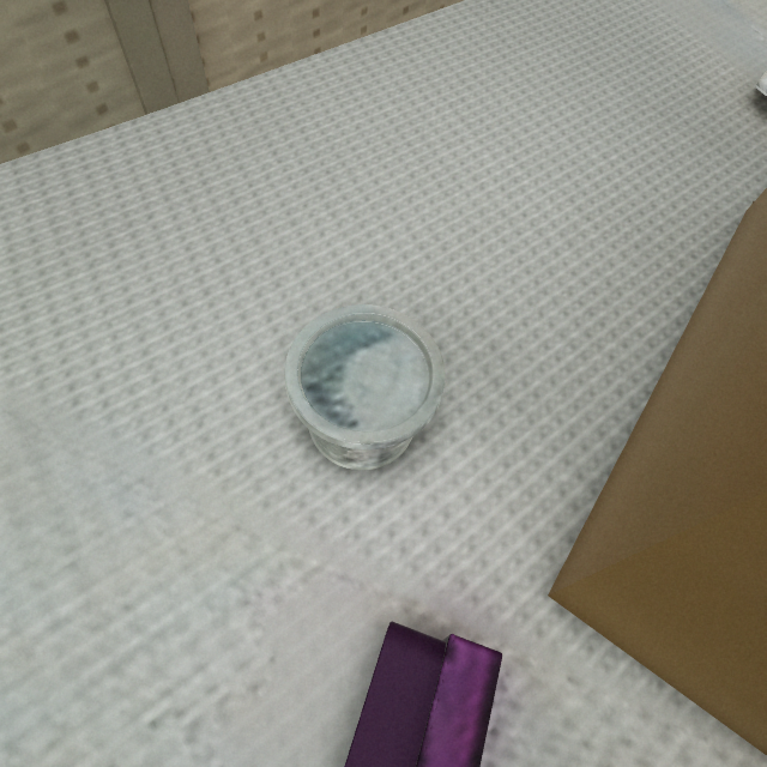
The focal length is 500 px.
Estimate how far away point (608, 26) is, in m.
0.393
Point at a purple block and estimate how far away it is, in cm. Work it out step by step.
Location: (409, 690)
Opposite edges: (367, 693), (490, 720)
Size in the image = sqrt((490 - 367)**2 + (720 - 693)**2) = 126 px
Physical size ~ 3.6 cm
Distance = focal length * physical size / size in the image = 500 * 3.6 / 126 = 14.3 cm
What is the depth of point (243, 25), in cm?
42.5
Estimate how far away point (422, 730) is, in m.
0.143
